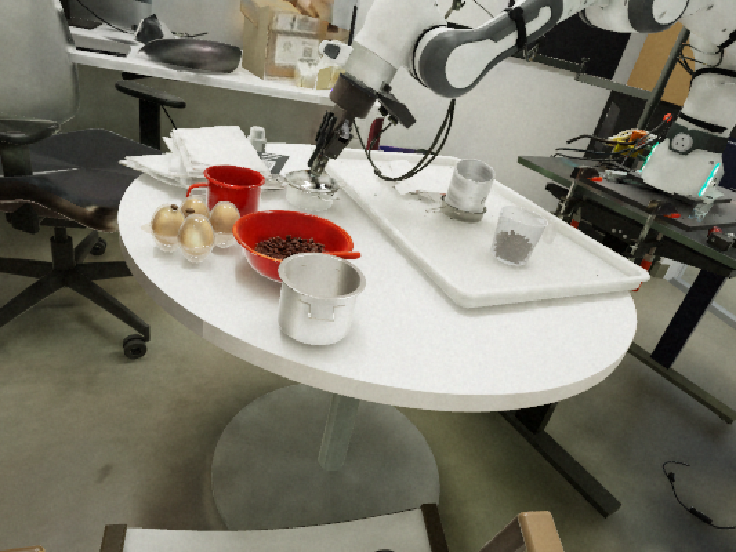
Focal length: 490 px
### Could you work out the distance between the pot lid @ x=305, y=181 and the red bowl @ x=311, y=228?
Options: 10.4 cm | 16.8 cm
16.8 cm

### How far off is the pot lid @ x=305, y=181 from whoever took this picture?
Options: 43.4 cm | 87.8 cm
87.8 cm

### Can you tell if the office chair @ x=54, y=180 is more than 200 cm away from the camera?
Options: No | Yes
No

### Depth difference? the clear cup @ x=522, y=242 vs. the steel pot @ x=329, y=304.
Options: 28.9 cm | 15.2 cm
28.9 cm

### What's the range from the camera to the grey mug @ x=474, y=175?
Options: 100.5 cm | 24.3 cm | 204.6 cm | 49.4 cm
100.5 cm

